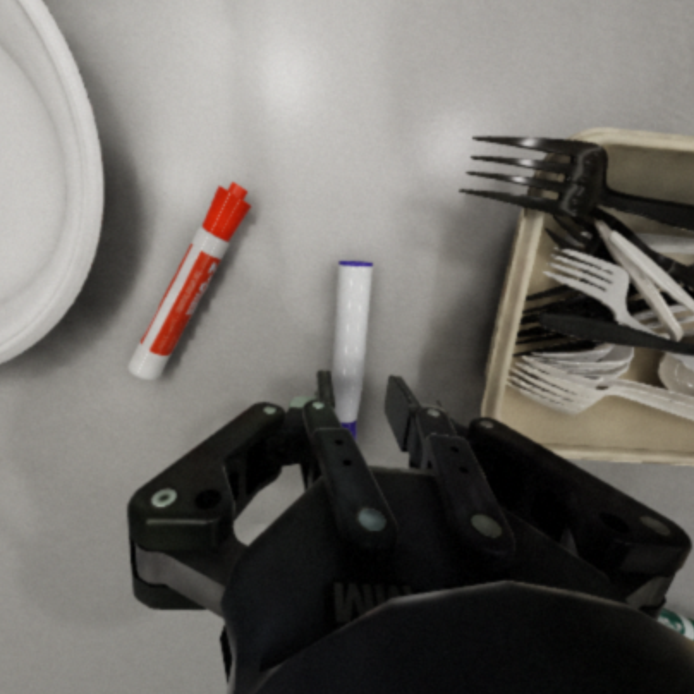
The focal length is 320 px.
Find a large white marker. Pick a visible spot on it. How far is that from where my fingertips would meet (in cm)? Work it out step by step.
Where the fingertips would meet: at (358, 392), depth ≈ 17.2 cm
Large white marker: at (353, 342), depth ≈ 18.0 cm
Forward = object depth − fingertip depth = 18.0 − 17.2 = 0.8 cm
Right of the fingertips ≈ -0.2 cm
Down from the fingertips ≈ -2.5 cm
Distance = √(forward² + right² + down²) = √(0.8² + (-0.2)² + (-2.5)²) = 2.6 cm
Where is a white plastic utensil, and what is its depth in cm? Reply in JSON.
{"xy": [658, 303], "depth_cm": 17.7}
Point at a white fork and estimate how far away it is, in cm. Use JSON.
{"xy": [612, 298], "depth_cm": 16.3}
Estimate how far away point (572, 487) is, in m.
0.092
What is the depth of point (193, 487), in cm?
7.9
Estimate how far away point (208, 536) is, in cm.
7.1
